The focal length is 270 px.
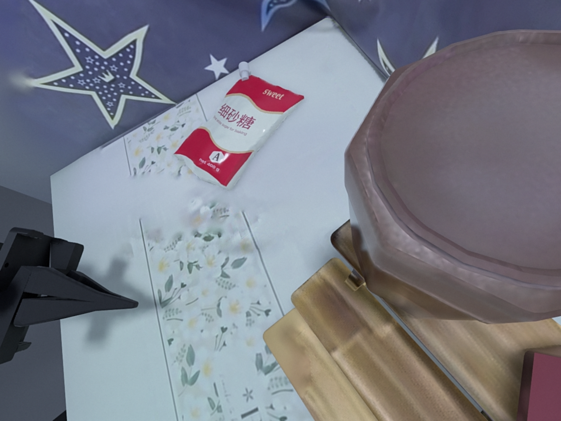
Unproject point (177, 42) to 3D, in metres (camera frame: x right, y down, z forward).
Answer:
(-0.162, -0.265, 0.422)

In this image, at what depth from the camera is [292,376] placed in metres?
0.239

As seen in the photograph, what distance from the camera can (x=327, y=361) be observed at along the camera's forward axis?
236 mm

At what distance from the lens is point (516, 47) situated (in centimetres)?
6.4

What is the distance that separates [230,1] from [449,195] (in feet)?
1.519

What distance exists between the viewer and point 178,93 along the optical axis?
0.481 m

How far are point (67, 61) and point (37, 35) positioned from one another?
0.127 feet

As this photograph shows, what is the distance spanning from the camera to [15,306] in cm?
20.3

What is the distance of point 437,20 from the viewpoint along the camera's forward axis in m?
0.229

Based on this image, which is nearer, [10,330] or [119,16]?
[10,330]

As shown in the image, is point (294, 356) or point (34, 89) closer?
point (294, 356)

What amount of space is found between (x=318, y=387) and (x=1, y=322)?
25.4 centimetres

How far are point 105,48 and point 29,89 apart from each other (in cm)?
12.9

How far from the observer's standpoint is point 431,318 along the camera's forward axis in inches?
4.42

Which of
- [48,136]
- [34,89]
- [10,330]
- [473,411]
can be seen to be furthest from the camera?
[48,136]

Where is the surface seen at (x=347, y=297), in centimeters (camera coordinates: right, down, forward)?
(5.1, 6.6, 20.3)

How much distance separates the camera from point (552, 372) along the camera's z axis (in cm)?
10.3

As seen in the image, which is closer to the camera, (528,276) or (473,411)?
(528,276)

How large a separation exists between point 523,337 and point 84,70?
558 mm

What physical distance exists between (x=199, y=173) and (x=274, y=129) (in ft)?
0.431

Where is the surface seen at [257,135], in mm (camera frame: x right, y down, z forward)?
(-35, -111, 396)

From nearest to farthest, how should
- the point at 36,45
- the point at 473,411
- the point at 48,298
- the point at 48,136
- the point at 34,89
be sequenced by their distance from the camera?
the point at 473,411 → the point at 48,298 → the point at 36,45 → the point at 34,89 → the point at 48,136

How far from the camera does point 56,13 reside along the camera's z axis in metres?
0.338
